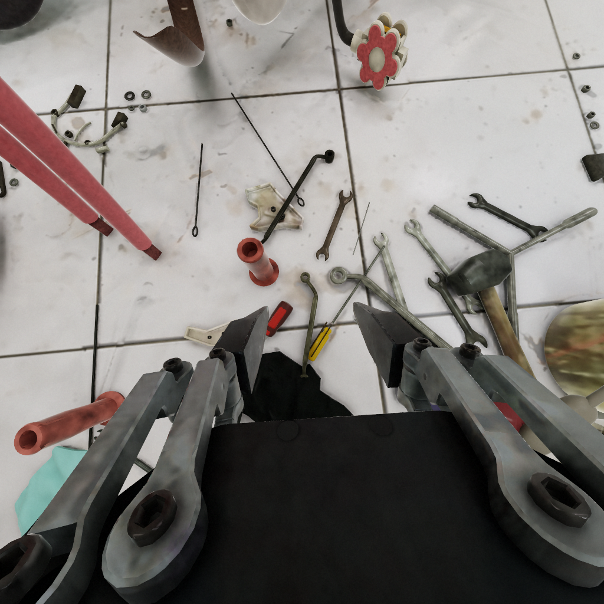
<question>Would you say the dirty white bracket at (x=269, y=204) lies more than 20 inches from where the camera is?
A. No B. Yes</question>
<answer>A</answer>
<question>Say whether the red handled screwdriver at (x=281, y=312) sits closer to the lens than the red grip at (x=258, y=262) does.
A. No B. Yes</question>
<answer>A</answer>
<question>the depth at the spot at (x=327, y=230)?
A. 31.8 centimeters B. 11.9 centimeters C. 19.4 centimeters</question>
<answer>A</answer>
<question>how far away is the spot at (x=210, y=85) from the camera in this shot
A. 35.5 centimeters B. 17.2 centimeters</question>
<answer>A</answer>
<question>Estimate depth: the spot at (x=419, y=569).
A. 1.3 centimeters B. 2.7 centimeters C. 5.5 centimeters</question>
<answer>B</answer>
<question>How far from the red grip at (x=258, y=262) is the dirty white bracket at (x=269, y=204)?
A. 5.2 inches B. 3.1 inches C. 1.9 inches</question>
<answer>A</answer>
